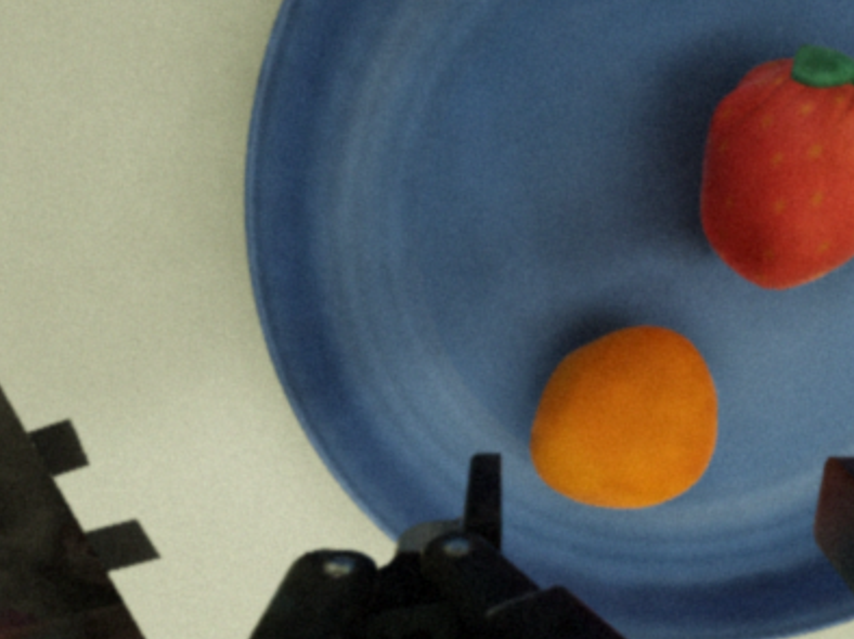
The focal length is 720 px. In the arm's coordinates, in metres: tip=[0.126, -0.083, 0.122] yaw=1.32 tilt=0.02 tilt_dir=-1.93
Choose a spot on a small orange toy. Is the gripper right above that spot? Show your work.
Small orange toy: at (655, 393)
Where the gripper would land: (637, 432)
Offset right in the image: about 0.004 m
Offset up in the image: about 0.011 m
Image right, in the arm's axes = (cos(yaw), sin(yaw)) = (cos(1.32), sin(1.32)) = (0.248, 0.969)
Image up, in the arm's axes = (-sin(yaw), cos(yaw)) = (-0.969, 0.248)
Move = offset right * image right + offset up * image up = 0.004 * (0.248, 0.969) + 0.011 * (-0.969, 0.248) = (-0.010, 0.007) m
New position = tip + move = (0.126, -0.083) + (-0.010, 0.007) = (0.116, -0.076) m
Length of the move = sqrt((-0.010)^2 + 0.007^2) = 0.012 m
Lined up (within 0.02 m)? 0.012 < 0.02, so yes
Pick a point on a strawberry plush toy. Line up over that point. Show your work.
Strawberry plush toy: at (818, 148)
Where the gripper would land: (637, 432)
Offset right in the image: about 0.033 m
Offset up in the image: about 0.072 m
Image right, in the arm's axes = (cos(yaw), sin(yaw)) = (cos(1.32), sin(1.32)) = (0.248, 0.969)
Image up, in the arm's axes = (-sin(yaw), cos(yaw)) = (-0.969, 0.248)
Move = offset right * image right + offset up * image up = 0.033 * (0.248, 0.969) + 0.072 * (-0.969, 0.248) = (-0.062, 0.050) m
New position = tip + move = (0.126, -0.083) + (-0.062, 0.050) = (0.064, -0.033) m
Length of the move = sqrt((-0.062)^2 + 0.050^2) = 0.080 m
Lined up to begin with (within 0.02 m)? 0.080 >= 0.02, so no
